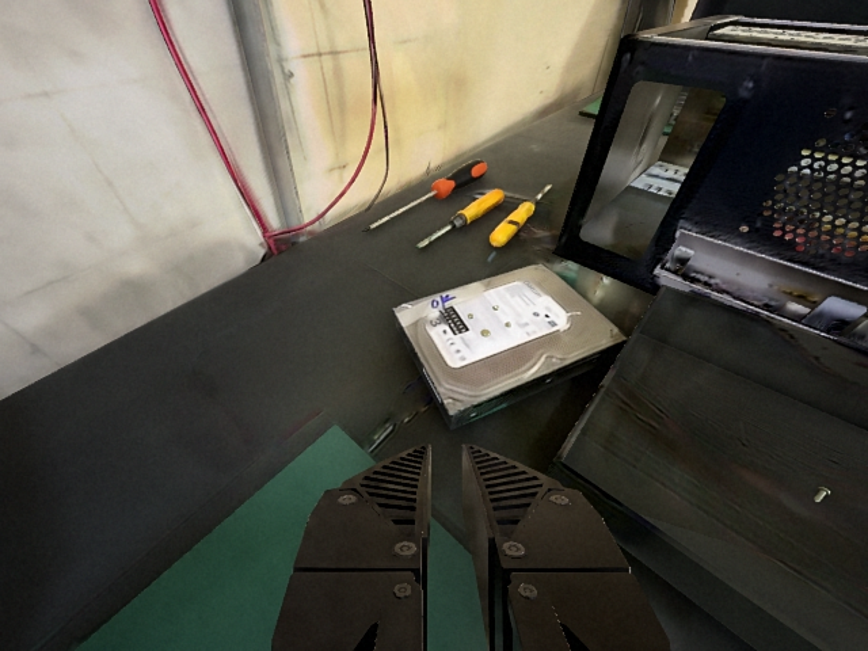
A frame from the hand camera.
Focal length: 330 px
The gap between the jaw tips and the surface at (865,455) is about 10 inches.
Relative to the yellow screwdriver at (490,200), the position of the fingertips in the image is lower.
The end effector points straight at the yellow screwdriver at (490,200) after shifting 2 inches right and 9 inches up.
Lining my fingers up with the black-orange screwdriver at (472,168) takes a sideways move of 2 inches right.
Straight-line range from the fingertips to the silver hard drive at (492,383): 3 inches.
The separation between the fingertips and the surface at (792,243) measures 11 inches.
